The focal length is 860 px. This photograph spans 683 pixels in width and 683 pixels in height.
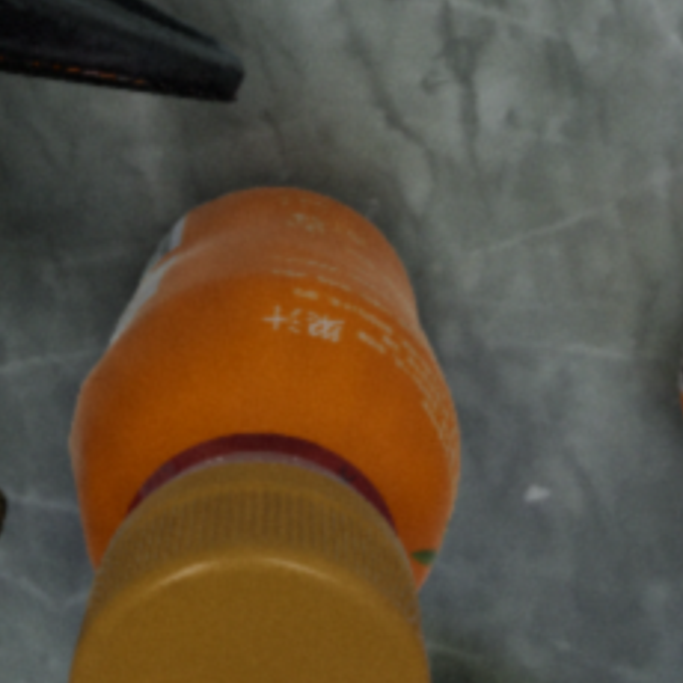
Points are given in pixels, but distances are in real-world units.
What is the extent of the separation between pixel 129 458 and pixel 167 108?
0.315 feet

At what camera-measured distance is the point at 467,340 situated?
212mm

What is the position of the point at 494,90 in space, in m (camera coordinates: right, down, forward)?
(0.034, -0.056, 0.188)

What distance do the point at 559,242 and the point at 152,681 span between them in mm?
142

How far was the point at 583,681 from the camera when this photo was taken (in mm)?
253

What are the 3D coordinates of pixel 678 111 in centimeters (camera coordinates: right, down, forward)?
(7.5, -5.2, 19.2)

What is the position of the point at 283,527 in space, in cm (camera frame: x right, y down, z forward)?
(-0.6, 1.9, 9.5)

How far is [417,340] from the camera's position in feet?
0.456

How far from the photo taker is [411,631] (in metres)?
0.096

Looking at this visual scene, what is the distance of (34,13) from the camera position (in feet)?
0.277

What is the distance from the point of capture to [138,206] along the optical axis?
0.638 feet

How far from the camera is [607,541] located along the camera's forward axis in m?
0.236

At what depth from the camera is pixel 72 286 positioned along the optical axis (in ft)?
0.660

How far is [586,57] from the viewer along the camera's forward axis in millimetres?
187
